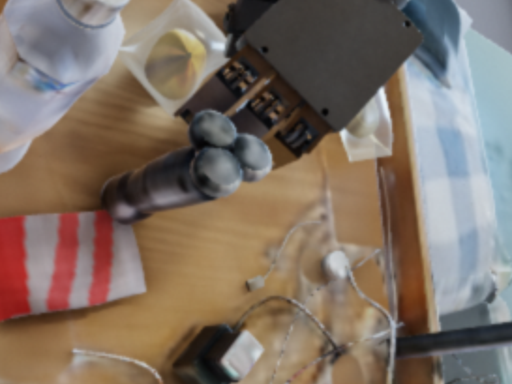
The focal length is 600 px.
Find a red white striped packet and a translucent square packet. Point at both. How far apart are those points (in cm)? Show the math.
Red white striped packet: pixel (19, 274), depth ≈ 35.0 cm
Translucent square packet: pixel (167, 60), depth ≈ 47.0 cm
Difference in the image plane ≈ 16.6 cm
Depth difference = 47.0 − 35.0 = 12.0 cm
Distance = √(difference in the image plane² + depth difference²) = √(16.6² + 12.0²) = 20.5 cm
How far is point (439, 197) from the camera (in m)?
0.843
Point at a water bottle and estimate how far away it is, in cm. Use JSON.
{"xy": [36, 88], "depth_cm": 26.0}
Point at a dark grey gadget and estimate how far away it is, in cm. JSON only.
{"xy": [180, 169], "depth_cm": 34.4}
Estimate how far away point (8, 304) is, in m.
0.339
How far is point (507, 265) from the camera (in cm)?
95.5
